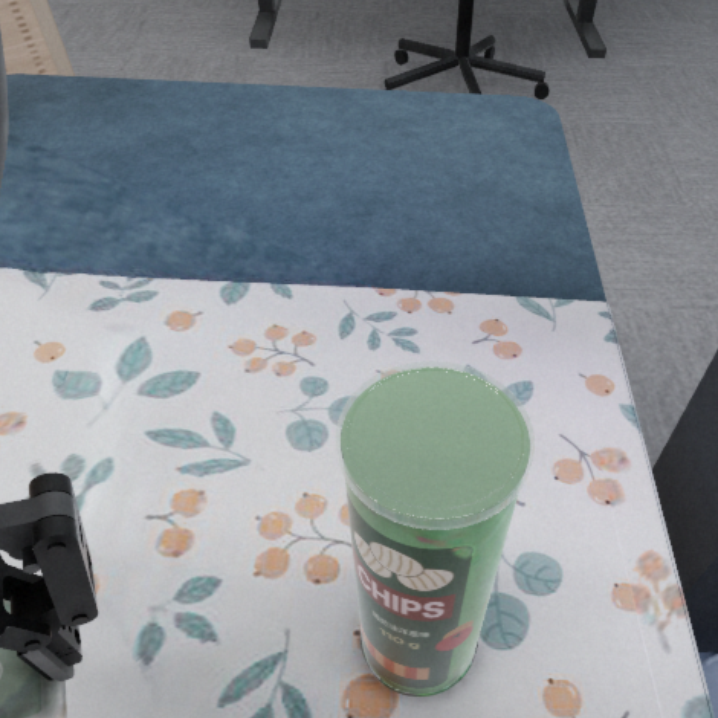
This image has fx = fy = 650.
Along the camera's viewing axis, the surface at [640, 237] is 187.1 cm out.
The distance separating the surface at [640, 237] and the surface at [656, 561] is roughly 169.2 cm.
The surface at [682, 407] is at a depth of 142.0 cm.
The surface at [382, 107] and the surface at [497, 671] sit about 67.3 cm from each other.
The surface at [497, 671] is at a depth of 34.5 cm.
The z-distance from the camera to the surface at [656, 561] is 38.5 cm.
